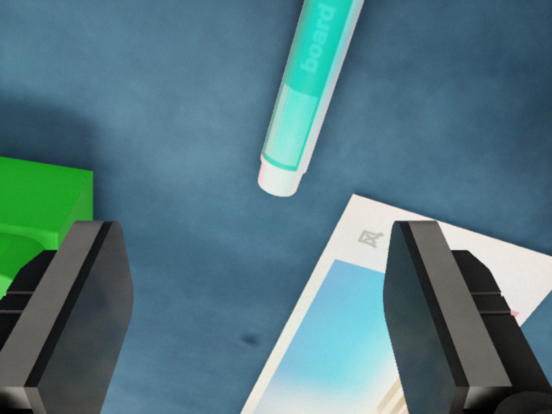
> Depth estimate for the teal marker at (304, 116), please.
The distance between the lens and the teal marker at (304, 116) is 16.4 centimeters.
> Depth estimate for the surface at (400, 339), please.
The distance between the lens and the surface at (400, 339) is 9.1 centimeters.
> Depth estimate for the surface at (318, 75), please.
The distance between the lens and the surface at (318, 75) is 15.7 centimeters.
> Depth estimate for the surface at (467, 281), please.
The distance between the lens and the surface at (467, 281) is 8.6 centimeters.
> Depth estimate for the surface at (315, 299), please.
The distance between the lens and the surface at (315, 299) is 22.5 centimeters.
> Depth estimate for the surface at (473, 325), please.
The distance between the lens and the surface at (473, 325) is 7.2 centimeters.
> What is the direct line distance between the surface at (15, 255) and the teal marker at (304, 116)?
Measured point to point, the surface at (15, 255) and the teal marker at (304, 116) are 9.3 centimeters apart.
